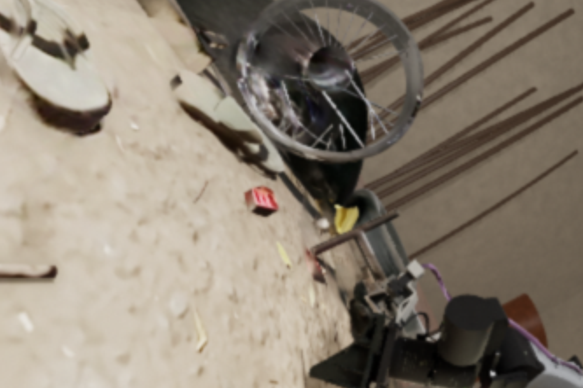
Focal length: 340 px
Give me the width of the sandal at column 186, row 88, please.
64 mm
I need to know which of the sandal at column 186, row 88 and the dark twig at column 21, row 270 is farther from the camera.
The sandal
